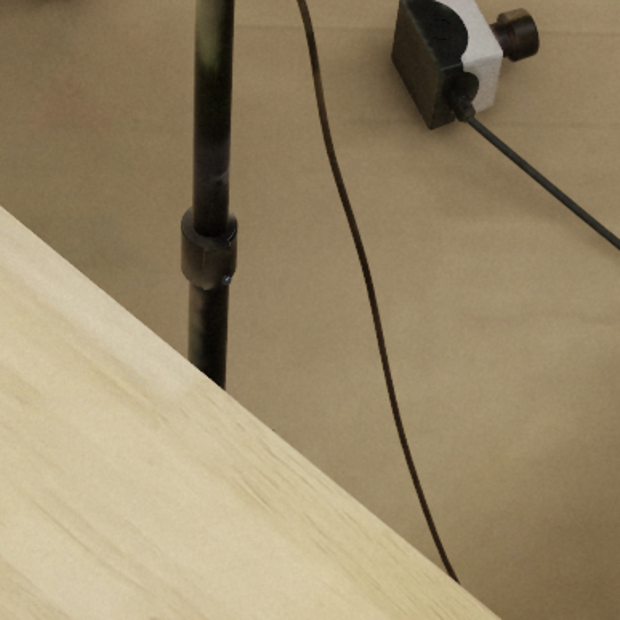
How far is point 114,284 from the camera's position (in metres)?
2.30

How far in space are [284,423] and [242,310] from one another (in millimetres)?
103

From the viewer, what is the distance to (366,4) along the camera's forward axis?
246.7 cm

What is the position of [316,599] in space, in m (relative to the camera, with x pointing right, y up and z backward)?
(0.003, -0.134, -1.408)

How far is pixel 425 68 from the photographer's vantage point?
7.759 ft

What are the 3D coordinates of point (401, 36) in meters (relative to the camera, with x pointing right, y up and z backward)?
(0.072, 0.216, -2.396)

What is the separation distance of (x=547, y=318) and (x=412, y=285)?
0.10 meters

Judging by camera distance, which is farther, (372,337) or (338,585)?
(372,337)

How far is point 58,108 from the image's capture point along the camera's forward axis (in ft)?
7.84

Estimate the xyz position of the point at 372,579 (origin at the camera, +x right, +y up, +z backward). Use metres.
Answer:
(0.029, -0.125, -1.416)

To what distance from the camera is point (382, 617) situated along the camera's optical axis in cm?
140.5

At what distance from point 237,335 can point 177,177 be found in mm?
152

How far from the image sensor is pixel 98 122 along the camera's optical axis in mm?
2385

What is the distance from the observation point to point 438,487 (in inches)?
87.68

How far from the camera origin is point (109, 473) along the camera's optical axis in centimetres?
143.6

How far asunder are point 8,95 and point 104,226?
0.15m

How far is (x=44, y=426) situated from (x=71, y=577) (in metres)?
0.08

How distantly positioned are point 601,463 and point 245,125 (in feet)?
1.30

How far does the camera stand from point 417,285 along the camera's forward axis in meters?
2.32
